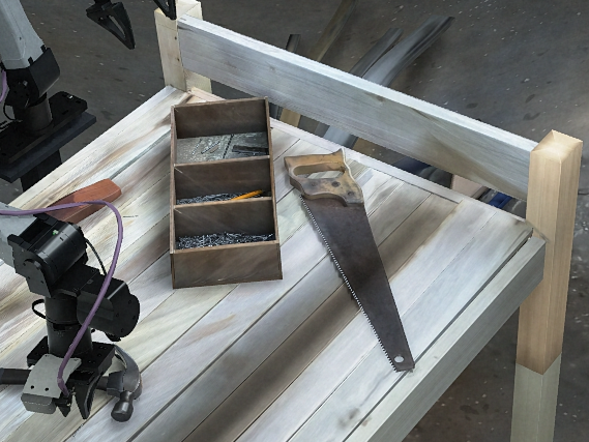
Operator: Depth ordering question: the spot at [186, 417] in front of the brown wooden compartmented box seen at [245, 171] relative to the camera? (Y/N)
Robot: Y
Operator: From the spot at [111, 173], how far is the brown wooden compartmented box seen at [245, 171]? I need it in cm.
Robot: about 25 cm
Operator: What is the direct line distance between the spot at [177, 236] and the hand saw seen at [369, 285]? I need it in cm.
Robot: about 32 cm
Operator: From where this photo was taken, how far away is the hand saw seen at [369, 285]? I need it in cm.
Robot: about 204 cm
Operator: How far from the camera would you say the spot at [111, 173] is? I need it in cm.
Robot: about 230 cm
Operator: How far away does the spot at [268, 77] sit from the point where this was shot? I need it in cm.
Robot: about 230 cm
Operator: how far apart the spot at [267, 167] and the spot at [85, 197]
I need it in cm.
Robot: about 30 cm
